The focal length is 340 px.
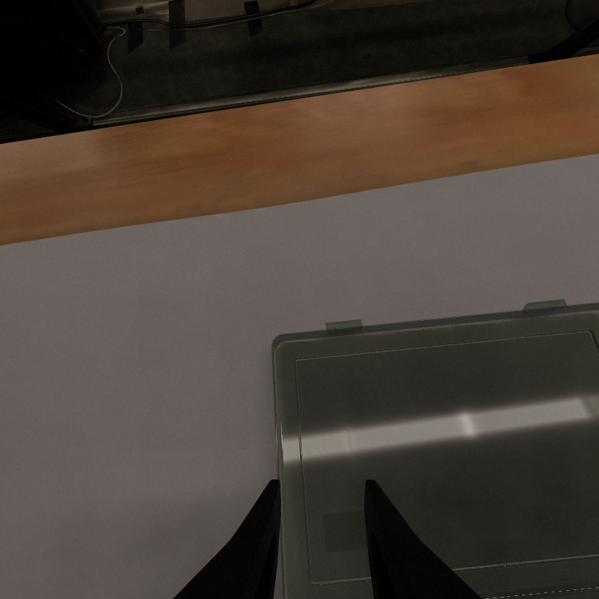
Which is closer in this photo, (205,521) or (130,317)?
(205,521)

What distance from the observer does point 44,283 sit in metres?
0.226

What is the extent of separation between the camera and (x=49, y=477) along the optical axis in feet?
0.623

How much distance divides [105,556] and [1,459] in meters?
0.082

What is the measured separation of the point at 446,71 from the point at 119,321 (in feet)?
4.090

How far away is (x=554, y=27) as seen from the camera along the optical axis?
1.156 meters

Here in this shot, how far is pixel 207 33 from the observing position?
122.8cm

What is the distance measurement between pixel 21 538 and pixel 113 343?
11.2cm

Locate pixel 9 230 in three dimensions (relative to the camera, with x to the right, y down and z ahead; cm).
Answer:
(-21.0, -4.9, 26.4)

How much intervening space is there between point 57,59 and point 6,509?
1286mm

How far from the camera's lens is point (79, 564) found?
0.576ft

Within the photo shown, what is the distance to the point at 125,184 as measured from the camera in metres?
0.270

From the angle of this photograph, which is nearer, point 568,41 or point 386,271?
point 386,271

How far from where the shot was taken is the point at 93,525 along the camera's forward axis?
18.1 cm

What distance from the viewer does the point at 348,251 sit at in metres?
0.219

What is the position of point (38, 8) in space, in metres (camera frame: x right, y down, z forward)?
(-0.665, -0.741, 0.971)

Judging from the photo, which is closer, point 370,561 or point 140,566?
point 370,561

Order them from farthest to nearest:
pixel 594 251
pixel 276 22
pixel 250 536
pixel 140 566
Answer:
1. pixel 276 22
2. pixel 594 251
3. pixel 140 566
4. pixel 250 536

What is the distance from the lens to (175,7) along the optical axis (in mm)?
1267

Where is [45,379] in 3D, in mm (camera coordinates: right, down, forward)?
(-150, 48, 207)

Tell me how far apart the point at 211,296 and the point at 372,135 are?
0.175 metres

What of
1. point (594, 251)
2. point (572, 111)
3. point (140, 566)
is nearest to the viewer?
point (140, 566)

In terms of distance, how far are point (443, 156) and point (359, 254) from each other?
11.4 cm
